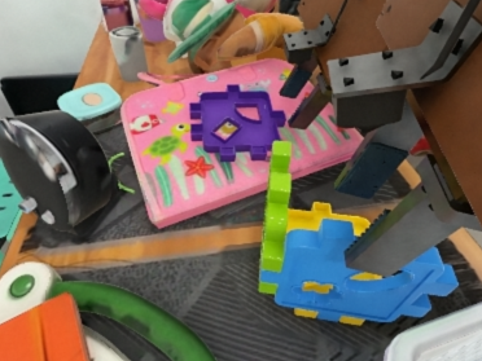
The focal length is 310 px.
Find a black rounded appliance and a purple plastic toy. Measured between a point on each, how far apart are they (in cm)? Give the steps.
Black rounded appliance: pixel (38, 170), depth ≈ 28.8 cm
Purple plastic toy: pixel (253, 142), depth ≈ 37.9 cm
Offset across the image ≈ 21.7 cm
Depth offset = 37.9 - 28.8 = 9.1 cm
Straight-line distance = sqrt(offset across the image^2 + depth offset^2) = sqrt(21.7^2 + 9.1^2) = 23.5 cm
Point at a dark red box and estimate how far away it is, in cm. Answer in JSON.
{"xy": [121, 13], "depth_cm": 58.4}
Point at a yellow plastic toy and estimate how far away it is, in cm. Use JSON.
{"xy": [319, 265], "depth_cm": 20.9}
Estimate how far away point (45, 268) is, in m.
0.28
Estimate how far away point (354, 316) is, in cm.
24.8
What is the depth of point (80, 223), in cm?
32.6
